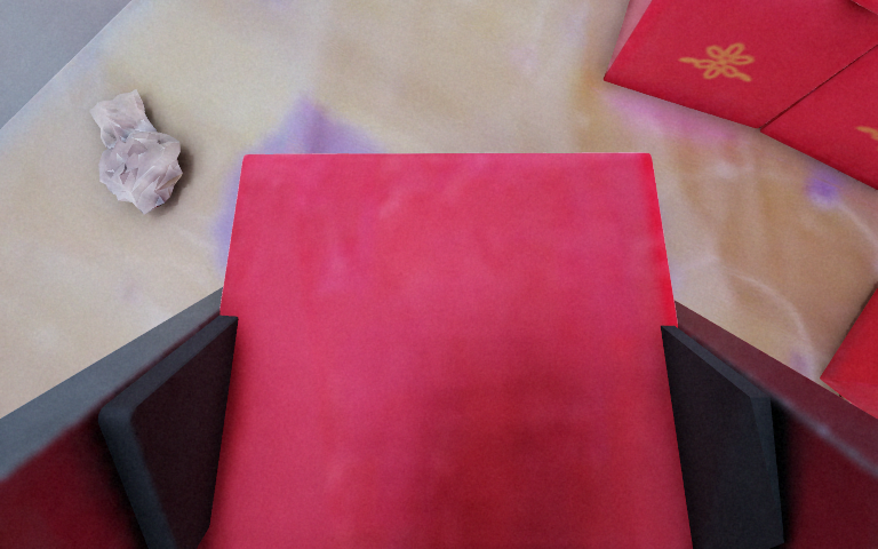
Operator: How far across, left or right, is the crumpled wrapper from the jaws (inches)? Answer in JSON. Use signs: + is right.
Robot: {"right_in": -4.7}
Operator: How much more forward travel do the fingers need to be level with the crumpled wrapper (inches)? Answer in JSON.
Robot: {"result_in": 3.1}
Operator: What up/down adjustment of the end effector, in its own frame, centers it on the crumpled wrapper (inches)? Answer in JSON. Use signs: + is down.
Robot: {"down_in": -1.0}
